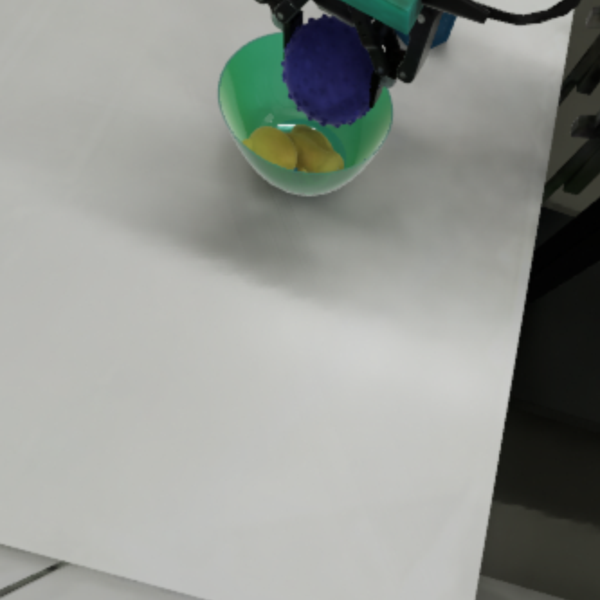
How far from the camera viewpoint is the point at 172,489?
374 mm

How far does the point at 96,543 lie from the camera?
1.186 feet

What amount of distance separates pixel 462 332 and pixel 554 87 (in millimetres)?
358

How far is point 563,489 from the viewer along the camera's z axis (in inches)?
41.89

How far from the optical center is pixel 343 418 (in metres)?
0.394

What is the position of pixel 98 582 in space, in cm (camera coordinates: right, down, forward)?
(-13.4, 19.8, 33.8)

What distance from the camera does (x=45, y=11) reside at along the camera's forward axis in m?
0.525

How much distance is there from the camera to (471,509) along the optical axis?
0.371m

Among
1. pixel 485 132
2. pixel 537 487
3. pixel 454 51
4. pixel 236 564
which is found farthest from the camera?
pixel 537 487

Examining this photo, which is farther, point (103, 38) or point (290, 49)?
point (103, 38)

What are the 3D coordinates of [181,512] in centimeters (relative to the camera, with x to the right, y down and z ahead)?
(-8.6, 16.6, 36.9)

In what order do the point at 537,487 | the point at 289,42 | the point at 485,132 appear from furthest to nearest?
the point at 537,487 > the point at 485,132 > the point at 289,42

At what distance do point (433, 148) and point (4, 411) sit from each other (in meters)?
0.466

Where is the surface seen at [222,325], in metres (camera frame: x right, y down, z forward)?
(-0.062, 0.023, 0.420)

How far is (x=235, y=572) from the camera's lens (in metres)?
0.355

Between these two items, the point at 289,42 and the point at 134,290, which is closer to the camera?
the point at 289,42

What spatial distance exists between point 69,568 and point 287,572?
156 millimetres

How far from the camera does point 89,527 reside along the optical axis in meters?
0.365

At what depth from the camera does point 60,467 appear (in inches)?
14.91

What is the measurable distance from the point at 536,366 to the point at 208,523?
0.860 meters

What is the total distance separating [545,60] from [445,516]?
0.560 m

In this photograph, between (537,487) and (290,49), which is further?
(537,487)

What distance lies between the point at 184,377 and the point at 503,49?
21.36 inches
